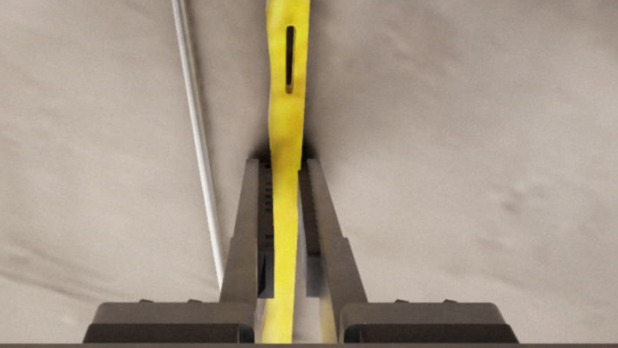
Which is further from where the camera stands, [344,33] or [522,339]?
[522,339]

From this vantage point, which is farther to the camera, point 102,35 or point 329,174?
point 329,174

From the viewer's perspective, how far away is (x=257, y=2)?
0.639 feet

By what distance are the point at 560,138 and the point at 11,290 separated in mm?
172

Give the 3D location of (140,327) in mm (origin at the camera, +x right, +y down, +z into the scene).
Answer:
(-26, 24, 112)

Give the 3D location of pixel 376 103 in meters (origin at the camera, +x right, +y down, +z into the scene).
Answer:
(0.019, -0.020, 0.208)

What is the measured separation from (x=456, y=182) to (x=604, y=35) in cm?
5.7

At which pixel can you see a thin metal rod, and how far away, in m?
(190, 80), 0.198 m

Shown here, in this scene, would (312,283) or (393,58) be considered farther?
(393,58)

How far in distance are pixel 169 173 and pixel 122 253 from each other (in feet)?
0.101

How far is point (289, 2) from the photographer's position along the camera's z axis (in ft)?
0.612

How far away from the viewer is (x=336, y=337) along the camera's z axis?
127 mm

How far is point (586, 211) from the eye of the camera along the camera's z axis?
0.226 meters

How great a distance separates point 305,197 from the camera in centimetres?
18.8

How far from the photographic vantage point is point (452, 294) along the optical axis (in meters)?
0.234

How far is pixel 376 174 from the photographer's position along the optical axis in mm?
217

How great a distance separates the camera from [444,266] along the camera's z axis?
23.0 cm

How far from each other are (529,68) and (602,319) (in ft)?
0.291
